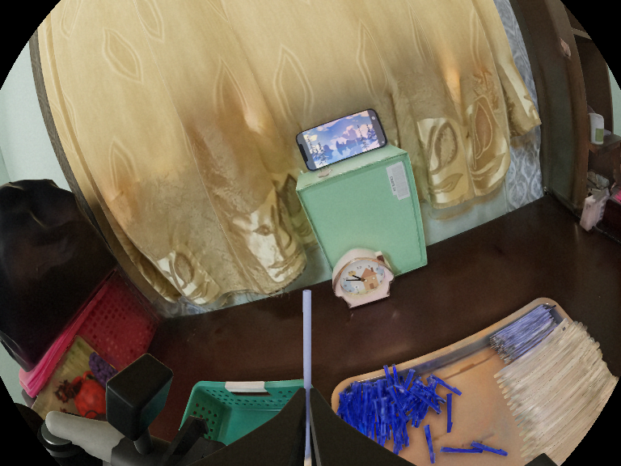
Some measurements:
Is the mint green box at pixel (386, 200) at less than 57 centimeters from the camera? Yes or no? yes
Is the spot at pixel (224, 191) at less than 20 centimeters from the camera? Yes or no? no
Is the phone at pixel (352, 140) at less than 20 centimeters from the camera? Yes or no? no
Is the gold curtain at pixel (208, 226) at less than 20 centimeters from the camera? Yes or no? no
Is the spot at pixel (373, 316) at less than 80 centimeters from the camera? Yes or no? yes
Is the pen barrel at pixel (540, 364) at less than 10 centimeters from the camera? Yes or no? no
Camera-to-spot at pixel (137, 404) range, in cm? roughly 6.8 centimeters
Looking at this photo, is the spot at pixel (218, 61) farther from the camera than the spot at pixel (480, 241)? Yes or no? no
